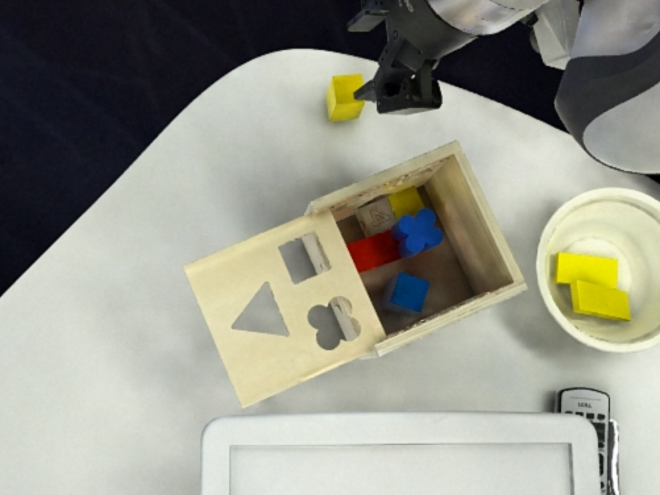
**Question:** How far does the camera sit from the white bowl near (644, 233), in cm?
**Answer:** approximately 94.2 cm

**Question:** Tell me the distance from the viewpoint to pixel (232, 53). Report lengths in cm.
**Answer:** approximately 172.6 cm

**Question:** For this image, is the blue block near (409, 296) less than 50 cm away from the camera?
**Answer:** no

